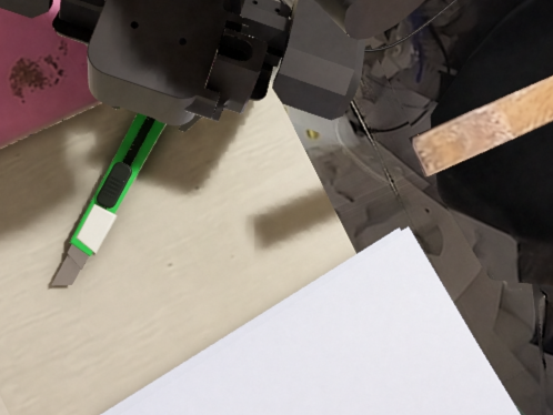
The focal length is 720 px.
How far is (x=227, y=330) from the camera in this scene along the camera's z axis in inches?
16.91

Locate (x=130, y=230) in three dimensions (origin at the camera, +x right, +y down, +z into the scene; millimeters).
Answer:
(-87, 13, 424)

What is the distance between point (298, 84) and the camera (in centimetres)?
33.4

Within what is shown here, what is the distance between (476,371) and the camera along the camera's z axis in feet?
1.472

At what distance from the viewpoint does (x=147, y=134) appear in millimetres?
424

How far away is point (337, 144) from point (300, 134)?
0.228 ft

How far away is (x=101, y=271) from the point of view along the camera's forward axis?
42.0cm

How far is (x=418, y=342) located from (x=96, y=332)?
0.633 ft

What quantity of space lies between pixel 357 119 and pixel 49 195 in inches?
34.81

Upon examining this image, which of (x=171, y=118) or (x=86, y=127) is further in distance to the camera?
(x=86, y=127)

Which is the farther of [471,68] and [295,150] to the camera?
[471,68]

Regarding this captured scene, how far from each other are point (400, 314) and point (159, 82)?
236mm

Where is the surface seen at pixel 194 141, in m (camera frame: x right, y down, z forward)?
(-0.050, -0.040, 0.435)

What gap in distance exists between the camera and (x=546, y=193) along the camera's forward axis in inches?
38.71

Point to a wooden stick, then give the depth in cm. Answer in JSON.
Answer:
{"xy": [483, 127], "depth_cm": 35.2}

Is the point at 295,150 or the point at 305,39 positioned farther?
the point at 295,150

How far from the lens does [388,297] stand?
44.3 centimetres

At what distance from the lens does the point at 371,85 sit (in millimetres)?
1251

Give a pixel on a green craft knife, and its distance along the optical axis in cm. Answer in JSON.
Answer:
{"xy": [137, 134], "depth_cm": 42.2}
